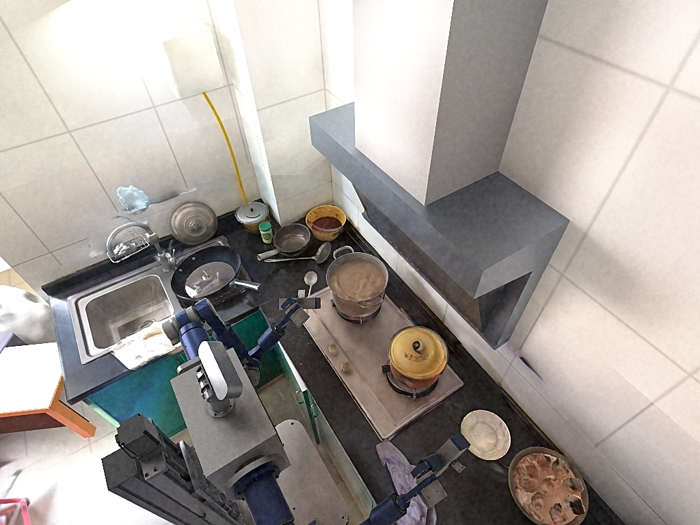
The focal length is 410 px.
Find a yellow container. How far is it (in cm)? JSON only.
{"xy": [323, 225], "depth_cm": 215.5}
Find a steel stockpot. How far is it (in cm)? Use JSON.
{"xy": [358, 272], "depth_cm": 176.2}
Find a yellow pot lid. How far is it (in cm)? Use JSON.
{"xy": [421, 356], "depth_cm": 146.3}
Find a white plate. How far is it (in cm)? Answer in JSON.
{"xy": [489, 441], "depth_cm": 144.7}
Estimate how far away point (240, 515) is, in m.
1.632
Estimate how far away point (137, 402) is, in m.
1.851
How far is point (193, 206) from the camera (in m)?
2.038
